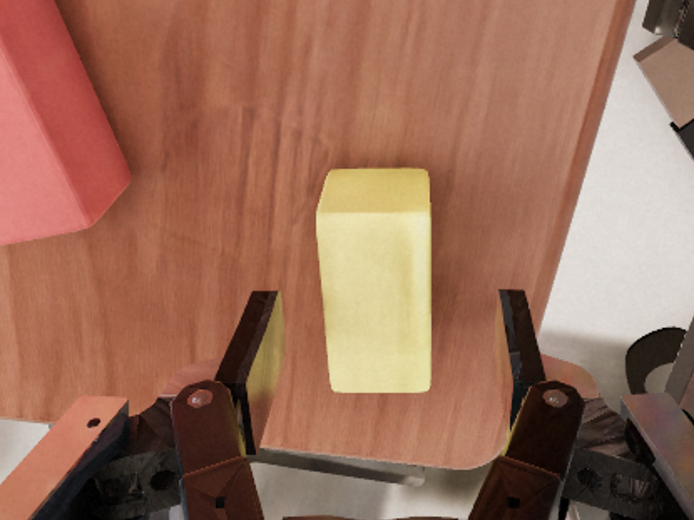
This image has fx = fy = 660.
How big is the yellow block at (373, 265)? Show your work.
Physical span ≈ 6.5 cm
Endpoints: (372, 169), (375, 392)
Span in the image = sqrt((375 - 372)^2 + (392 - 169)^2) = 223 px
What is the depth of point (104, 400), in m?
0.130
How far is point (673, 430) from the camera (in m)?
0.122
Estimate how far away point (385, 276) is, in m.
0.174
